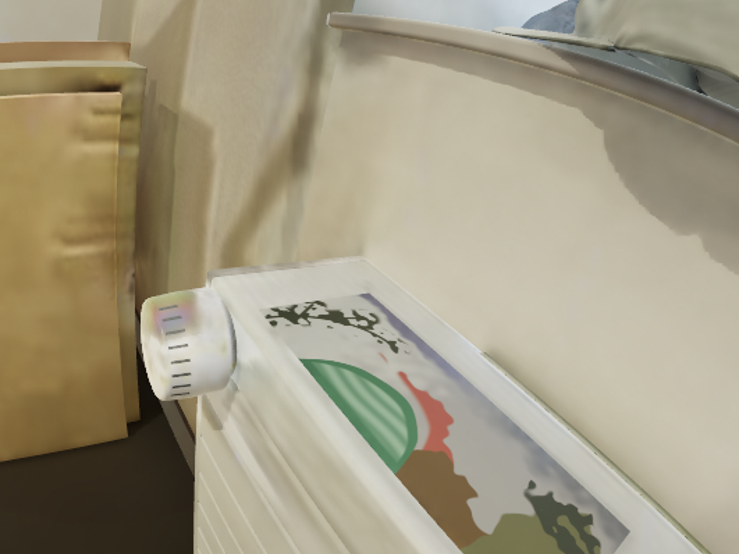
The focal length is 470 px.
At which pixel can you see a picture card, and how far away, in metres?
(535, 539), 0.151 metres

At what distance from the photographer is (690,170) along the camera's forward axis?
0.545 ft

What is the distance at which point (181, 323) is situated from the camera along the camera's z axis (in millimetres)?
218

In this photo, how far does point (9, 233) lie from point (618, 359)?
69.2 cm

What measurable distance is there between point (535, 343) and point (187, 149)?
22.79 inches

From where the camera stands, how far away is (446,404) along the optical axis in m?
0.211

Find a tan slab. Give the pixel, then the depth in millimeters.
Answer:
(0, 287), 525 millimeters

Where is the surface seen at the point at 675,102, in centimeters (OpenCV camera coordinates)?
(12.7, -7.1, 15.4)

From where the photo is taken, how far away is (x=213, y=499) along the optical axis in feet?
1.055

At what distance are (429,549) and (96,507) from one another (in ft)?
2.539

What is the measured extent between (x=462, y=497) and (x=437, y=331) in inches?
4.73

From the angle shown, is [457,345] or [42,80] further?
[42,80]

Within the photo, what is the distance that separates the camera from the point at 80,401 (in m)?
0.700

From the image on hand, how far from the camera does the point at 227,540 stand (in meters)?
0.308

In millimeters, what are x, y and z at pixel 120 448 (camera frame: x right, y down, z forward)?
(-484, 338, 778)

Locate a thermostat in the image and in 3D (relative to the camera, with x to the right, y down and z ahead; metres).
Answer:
(188, 347), at (-0.089, 0.035, 0.216)

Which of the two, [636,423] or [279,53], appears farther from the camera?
[279,53]

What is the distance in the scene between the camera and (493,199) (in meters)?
0.252

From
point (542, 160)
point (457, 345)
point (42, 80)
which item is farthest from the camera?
point (42, 80)

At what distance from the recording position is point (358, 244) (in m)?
0.349
